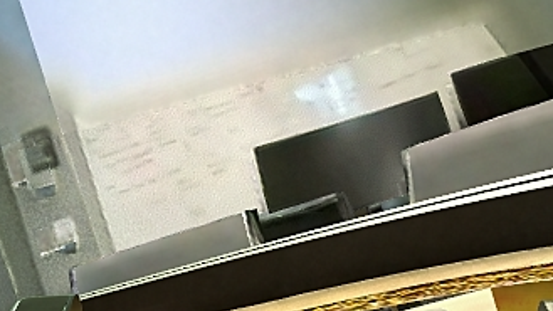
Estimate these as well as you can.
Let me know the depth of pixel (316, 253). [cm]
Around 50.2 cm.
In this picture, how far from the camera is pixel (308, 259) (cm)?
Roughly 50.4 cm from the viewpoint.
Can you measure pixel (308, 259) to pixel (484, 229) (cm)?
7.9 cm
what is distance of pixel (484, 229) to the camera
[cm]
Around 45.2 cm.
How far is pixel (511, 216) away from pixel (525, 219) (cm)?
Roughly 0.5 cm.
What's the distance to pixel (495, 281) from the camera position (cm)?
Roughly 42.7 cm from the viewpoint.
How far does the camera sit from pixel (525, 219) (cm)?
It's about 43.9 cm away.
So how far away from us is pixel (531, 237) in this picture (cm)?
Roughly 43.8 cm from the viewpoint.
